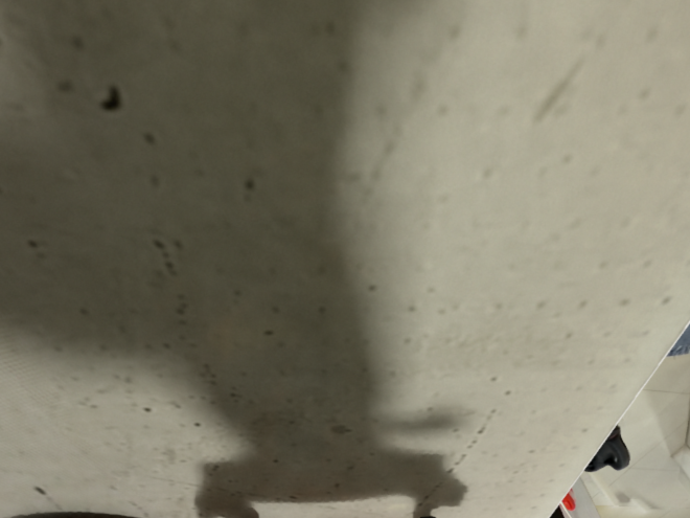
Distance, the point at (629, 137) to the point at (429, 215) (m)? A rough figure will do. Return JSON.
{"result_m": 0.04}
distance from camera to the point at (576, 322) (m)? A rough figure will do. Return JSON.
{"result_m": 0.11}
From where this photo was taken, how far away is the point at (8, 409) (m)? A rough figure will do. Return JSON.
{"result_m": 0.13}
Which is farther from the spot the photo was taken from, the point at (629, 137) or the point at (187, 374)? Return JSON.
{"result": "point at (187, 374)"}
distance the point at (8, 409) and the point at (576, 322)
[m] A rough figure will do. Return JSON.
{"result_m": 0.17}
